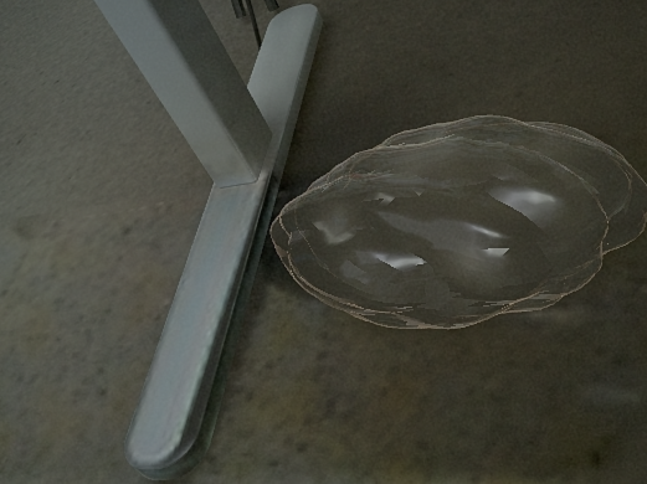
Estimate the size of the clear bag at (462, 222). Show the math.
Actual span ≈ 30.0 cm
Edges: (283, 264), (643, 180)
Apparent span = √((643 − 283)² + (264 − 180)²) = 370 px
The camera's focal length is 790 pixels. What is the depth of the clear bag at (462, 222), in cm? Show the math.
Distance = focal length × actual span ÷ apparent span = 790 × 30.0 ÷ 370 = 64.1 cm
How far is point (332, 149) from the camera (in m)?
0.883
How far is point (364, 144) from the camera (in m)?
0.868
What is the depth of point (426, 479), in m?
0.577
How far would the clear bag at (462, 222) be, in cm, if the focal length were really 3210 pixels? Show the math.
Distance = focal length × actual span ÷ apparent span = 3210 × 30.0 ÷ 370 = 260.3 cm
